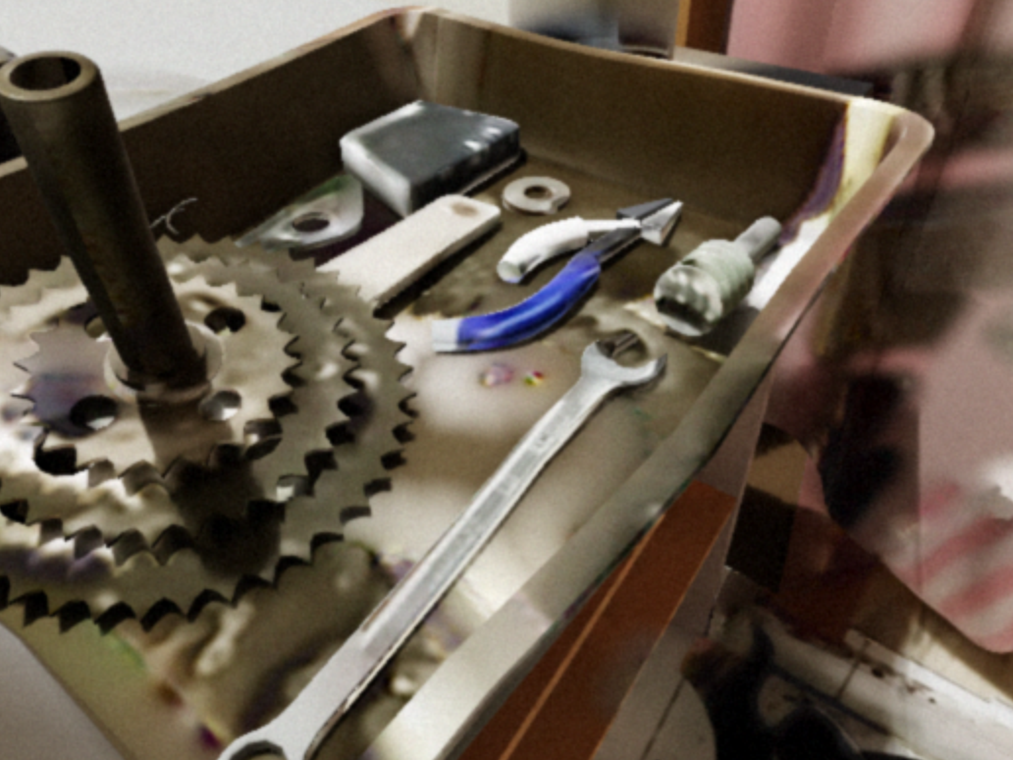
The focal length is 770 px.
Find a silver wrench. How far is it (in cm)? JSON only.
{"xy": [525, 464], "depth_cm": 26.7}
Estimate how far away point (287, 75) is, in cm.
40.5
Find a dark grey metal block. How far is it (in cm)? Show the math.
Location: (411, 150)
Endpoints: (361, 182), (502, 118)
Apparent size = sqrt((502 - 361)**2 + (182 - 118)**2) = 155 px
Actual size ~ 9.1 cm
Depth = focal length * actual size / apparent size = 770 * 9.1 / 155 = 45.2 cm
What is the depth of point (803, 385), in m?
0.838
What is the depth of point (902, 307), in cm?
73.1
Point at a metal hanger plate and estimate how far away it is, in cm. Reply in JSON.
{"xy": [344, 220], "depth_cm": 39.9}
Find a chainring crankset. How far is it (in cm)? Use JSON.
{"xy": [179, 509], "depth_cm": 23.9}
